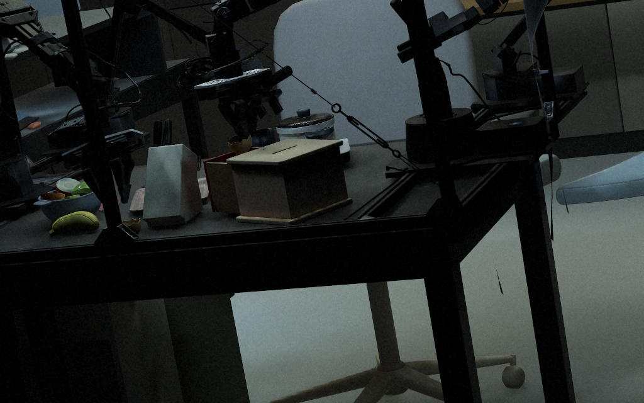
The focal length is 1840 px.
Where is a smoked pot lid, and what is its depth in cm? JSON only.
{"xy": [305, 121], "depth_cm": 353.9}
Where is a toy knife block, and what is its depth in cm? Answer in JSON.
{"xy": [171, 169], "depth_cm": 330.2}
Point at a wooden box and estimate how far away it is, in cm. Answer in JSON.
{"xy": [270, 186], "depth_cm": 315.1}
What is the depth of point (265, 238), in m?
3.054
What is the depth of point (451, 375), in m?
3.014
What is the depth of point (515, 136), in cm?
327.8
